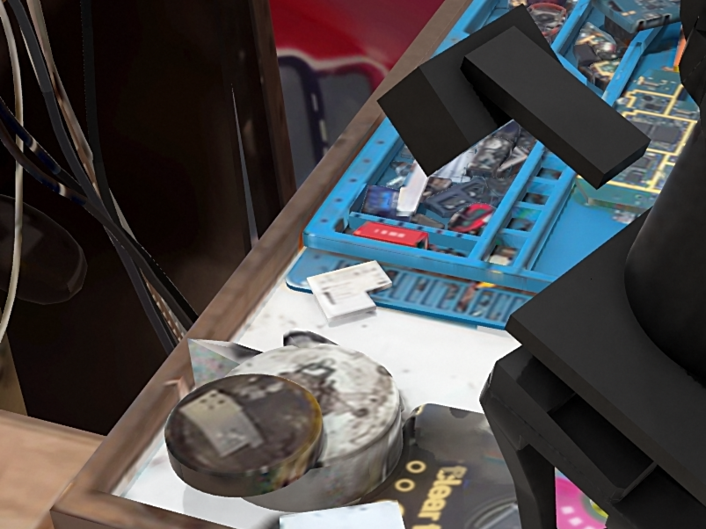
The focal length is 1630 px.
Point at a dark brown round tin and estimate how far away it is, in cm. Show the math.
Position in the image: (281, 446)
Edge pixels: (167, 448), (322, 422)
Span in pixels = √((322 − 167)² + (448 − 422)²) = 157 px
True span ≈ 5.2 cm
Distance = focal length × true span / span in pixels = 1630 × 5.2 / 157 = 54.0 cm
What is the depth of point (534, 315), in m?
0.391
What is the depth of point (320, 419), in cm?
54.3
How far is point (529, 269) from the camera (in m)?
0.650
